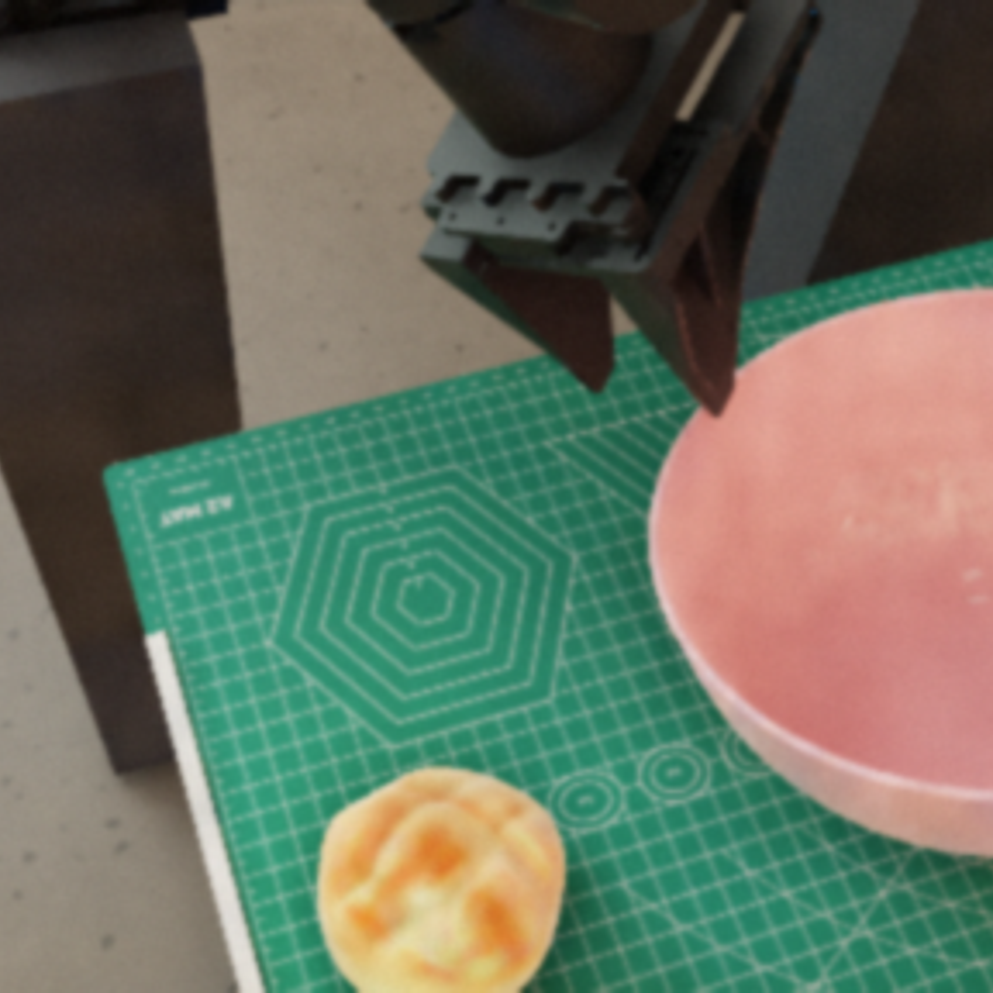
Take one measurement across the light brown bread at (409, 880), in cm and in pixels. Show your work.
True size: about 7.6 cm
Edge pixels: (318, 880), (565, 880)
Size in pixels = 565 - 318 = 247 px
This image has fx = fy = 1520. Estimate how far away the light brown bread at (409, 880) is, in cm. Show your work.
Distance = focal length * true size / size in pixels = 1520 * 7.6 / 247 = 46.8 cm
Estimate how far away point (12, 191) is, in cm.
68.1
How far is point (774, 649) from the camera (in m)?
0.53
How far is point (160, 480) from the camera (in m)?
0.58
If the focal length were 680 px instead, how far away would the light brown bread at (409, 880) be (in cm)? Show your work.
Distance = focal length * true size / size in pixels = 680 * 7.6 / 247 = 20.9 cm
